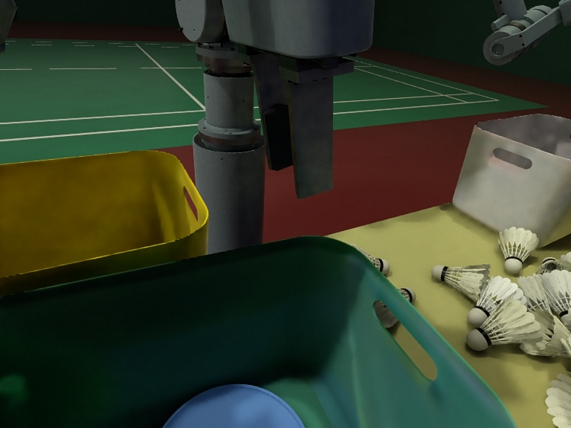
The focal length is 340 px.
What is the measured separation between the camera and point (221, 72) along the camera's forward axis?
2.145ft

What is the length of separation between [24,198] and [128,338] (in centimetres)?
27.1

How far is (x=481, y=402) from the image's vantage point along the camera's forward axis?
214 mm

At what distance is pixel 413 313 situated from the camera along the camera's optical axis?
10.23 inches

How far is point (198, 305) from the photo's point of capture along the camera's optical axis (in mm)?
317

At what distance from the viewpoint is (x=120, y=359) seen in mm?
310

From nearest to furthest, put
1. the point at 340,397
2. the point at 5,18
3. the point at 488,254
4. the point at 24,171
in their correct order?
the point at 5,18
the point at 340,397
the point at 24,171
the point at 488,254

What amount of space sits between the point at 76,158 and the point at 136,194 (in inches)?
3.51

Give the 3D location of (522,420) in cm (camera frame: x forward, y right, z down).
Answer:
(39.2, 27.4, 23.9)

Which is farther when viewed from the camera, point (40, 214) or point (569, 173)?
point (569, 173)

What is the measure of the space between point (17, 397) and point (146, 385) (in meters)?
0.105

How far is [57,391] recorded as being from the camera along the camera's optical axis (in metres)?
0.298

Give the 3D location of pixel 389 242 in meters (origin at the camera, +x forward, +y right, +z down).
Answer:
(0.671, 0.205, 0.057)

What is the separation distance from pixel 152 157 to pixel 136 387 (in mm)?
294

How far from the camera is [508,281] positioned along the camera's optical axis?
50.8 cm

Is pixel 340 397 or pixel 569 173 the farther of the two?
pixel 569 173

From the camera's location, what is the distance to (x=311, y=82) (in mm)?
211
